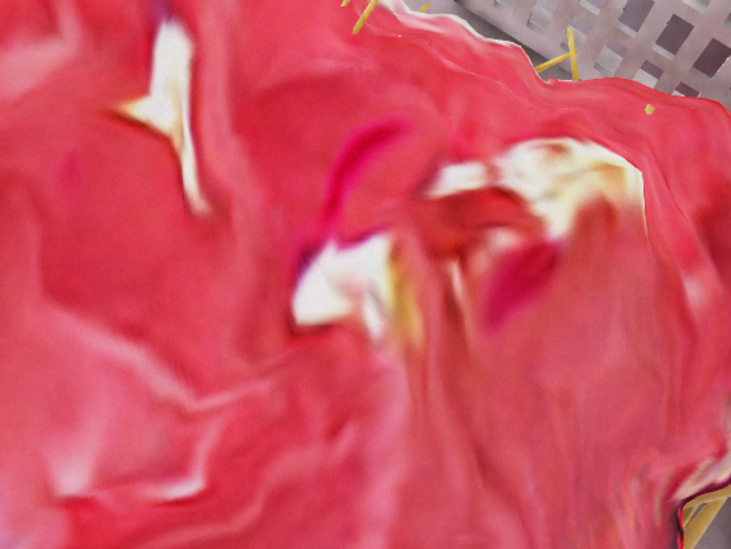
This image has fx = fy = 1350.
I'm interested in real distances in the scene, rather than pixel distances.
Pixel [262, 6] and pixel [645, 356] are 0.178 m apart.
Pixel [651, 202] and pixel [145, 60] are 0.178 m apart.
Pixel [357, 436] and pixel [300, 542] are 0.039 m apart.
